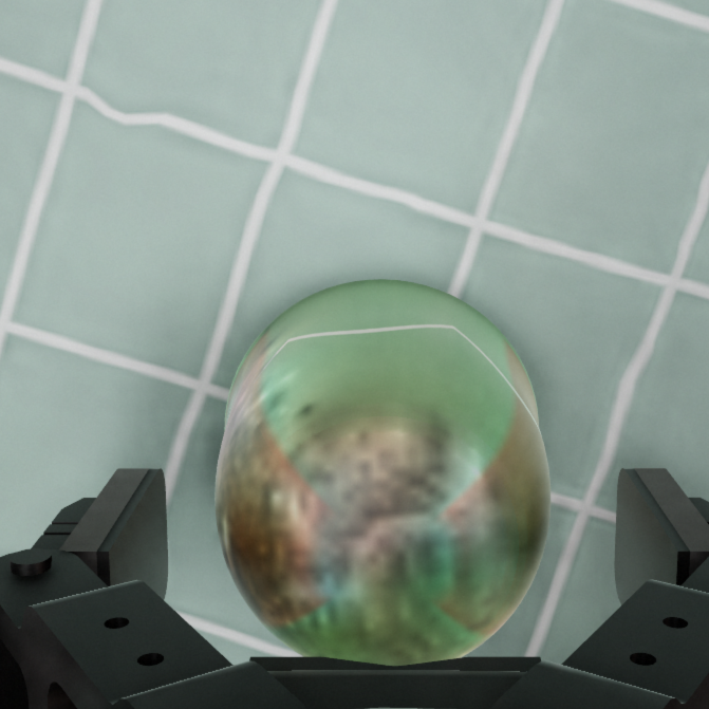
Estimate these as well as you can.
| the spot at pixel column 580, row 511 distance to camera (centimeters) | 22.5 |
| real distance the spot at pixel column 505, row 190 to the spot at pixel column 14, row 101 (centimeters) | 9.1 |
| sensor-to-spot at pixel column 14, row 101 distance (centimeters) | 21.1 |
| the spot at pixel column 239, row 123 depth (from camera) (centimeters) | 20.9 |
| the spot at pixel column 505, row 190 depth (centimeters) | 21.0 |
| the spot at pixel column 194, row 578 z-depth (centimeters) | 23.1 |
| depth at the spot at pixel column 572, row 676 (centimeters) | 10.1 |
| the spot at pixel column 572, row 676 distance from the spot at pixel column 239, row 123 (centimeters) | 13.5 |
